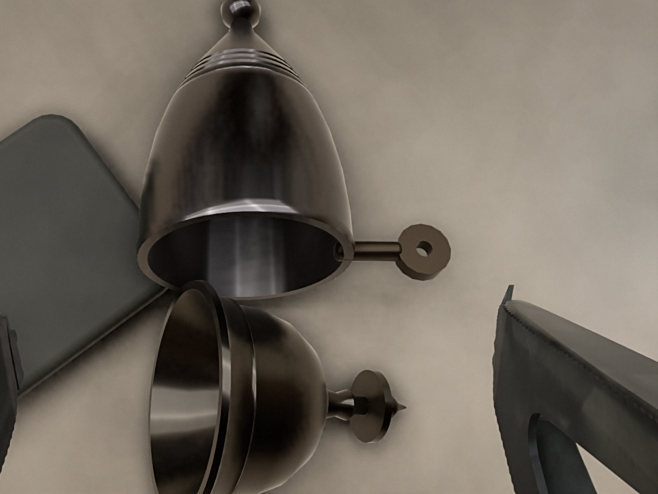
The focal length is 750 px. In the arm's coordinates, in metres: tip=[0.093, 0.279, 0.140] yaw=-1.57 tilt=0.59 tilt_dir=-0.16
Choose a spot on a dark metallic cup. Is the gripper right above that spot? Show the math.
Dark metallic cup: pixel (233, 395)
Going straight down, the gripper lands at: (247, 333)
Error right in the image ≈ -0.003 m
Error up in the image ≈ -0.012 m
Image right, in the arm's axes = (cos(yaw), sin(yaw)) = (cos(-1.57), sin(-1.57)) = (0.001, -1.000)
Image up, in the arm's axes = (-sin(yaw), cos(yaw)) = (1.000, 0.001)
Move = error right × image right + error up × image up = -0.003 × (0.001, -1.000) + (-0.012) × (1.000, 0.001) = (-0.012, 0.003) m
Target = tip + move = (0.093, 0.279) + (-0.012, 0.003) = (0.081, 0.282) m
Distance to move = √((-0.012)² + 0.003²) = 0.012 m
Lined up (within 0.02 m)? 0.012 < 0.02, so yes
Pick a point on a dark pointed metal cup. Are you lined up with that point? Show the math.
Dark pointed metal cup: pixel (282, 175)
Going straight down, the gripper lands at: (247, 333)
Error right in the image ≈ 0.006 m
Error up in the image ≈ 0.032 m
Image right, in the arm's axes = (cos(yaw), sin(yaw)) = (cos(-1.57), sin(-1.57)) = (0.001, -1.000)
Image up, in the arm's axes = (-sin(yaw), cos(yaw)) = (1.000, 0.001)
Move = error right × image right + error up × image up = 0.006 × (0.001, -1.000) + 0.032 × (1.000, 0.001) = (0.032, -0.006) m
Target = tip + move = (0.093, 0.279) + (0.032, -0.006) = (0.125, 0.273) m
Distance to move = √(0.032² + (-0.006)²) = 0.033 m
Lined up (within 0.02 m)? 0.033 ≥ 0.02, so no
